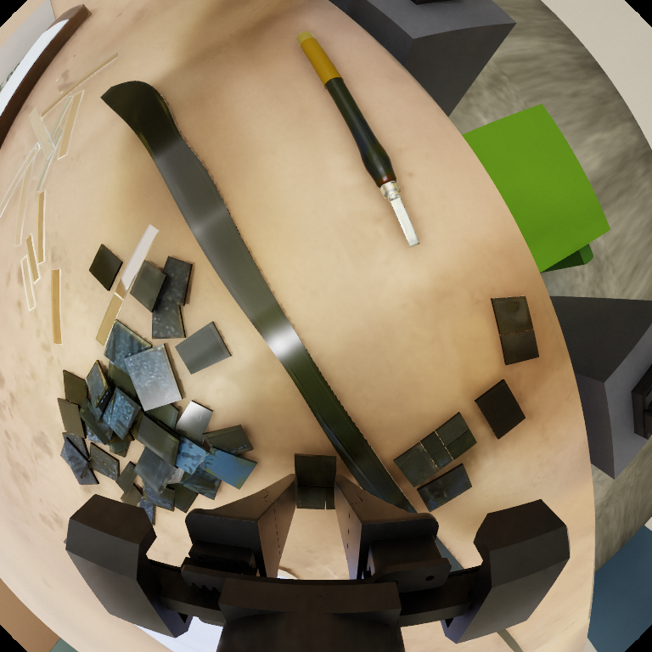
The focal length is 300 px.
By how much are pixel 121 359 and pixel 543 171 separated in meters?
0.787

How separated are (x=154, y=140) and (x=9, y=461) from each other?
38.2 centimetres

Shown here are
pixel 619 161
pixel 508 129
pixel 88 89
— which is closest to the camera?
pixel 88 89

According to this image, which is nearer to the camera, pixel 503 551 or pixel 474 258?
pixel 503 551

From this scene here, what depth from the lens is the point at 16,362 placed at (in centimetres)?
17.7

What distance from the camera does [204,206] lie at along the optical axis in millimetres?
164

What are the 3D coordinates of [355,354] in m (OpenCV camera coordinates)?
(0.017, 0.016, 0.175)

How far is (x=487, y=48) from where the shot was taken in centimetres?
19.0

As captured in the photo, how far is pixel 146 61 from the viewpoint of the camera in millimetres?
152

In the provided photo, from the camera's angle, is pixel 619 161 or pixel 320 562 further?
pixel 619 161

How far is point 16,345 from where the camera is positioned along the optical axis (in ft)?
0.576

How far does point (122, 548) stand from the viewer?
2.51 inches

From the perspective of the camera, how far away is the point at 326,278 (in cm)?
17.1

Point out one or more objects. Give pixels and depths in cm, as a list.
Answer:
- long dark strip (363, 463): 18.0 cm

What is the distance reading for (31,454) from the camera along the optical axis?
187 mm

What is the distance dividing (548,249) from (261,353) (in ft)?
2.078

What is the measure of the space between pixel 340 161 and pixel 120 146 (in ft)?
0.537

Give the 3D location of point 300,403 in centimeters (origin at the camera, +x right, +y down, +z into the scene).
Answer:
(-1.5, 4.7, 17.8)
